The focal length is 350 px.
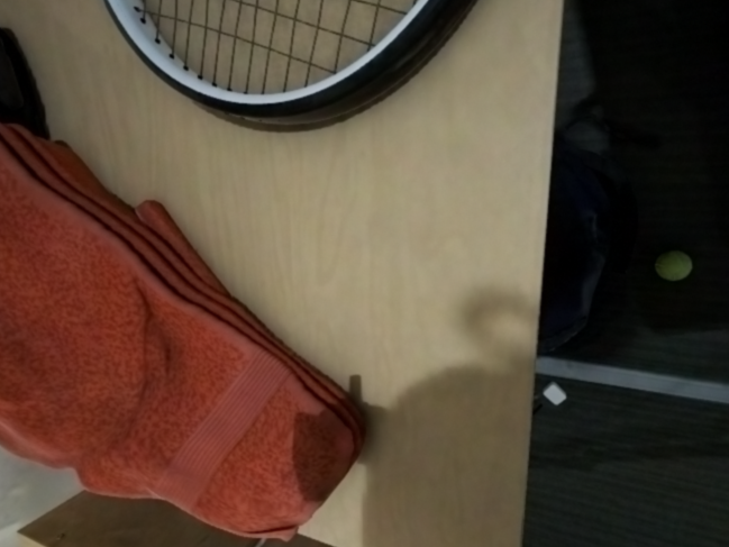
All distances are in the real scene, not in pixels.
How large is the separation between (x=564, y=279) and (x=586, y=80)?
0.455 metres

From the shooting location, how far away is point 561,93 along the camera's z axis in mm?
739

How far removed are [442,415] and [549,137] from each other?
16.0cm

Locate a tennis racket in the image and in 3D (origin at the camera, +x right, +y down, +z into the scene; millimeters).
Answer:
(434, 17), at (33, -110, 148)

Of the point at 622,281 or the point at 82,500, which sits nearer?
the point at 82,500

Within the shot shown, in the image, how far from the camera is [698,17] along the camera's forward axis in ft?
1.947

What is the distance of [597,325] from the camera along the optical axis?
0.772 m

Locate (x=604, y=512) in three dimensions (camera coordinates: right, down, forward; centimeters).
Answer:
(65.3, 64.0, 82.9)

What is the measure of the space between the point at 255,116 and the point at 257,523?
0.238 m

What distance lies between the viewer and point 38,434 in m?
0.279

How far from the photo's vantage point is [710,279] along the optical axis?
2.104 ft

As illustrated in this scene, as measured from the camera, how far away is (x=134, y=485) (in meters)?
0.267

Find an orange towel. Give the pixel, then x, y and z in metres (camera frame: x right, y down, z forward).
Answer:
[107, 331], at (-0.153, 0.037, 0.256)

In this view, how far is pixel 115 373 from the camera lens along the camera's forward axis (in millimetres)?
259

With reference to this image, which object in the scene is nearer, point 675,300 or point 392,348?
point 392,348

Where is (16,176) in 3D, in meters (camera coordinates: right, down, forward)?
(-0.210, -0.061, 0.269)

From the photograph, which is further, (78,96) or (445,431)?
(78,96)

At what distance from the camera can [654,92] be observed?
2.125 ft

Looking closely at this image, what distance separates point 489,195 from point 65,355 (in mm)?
285
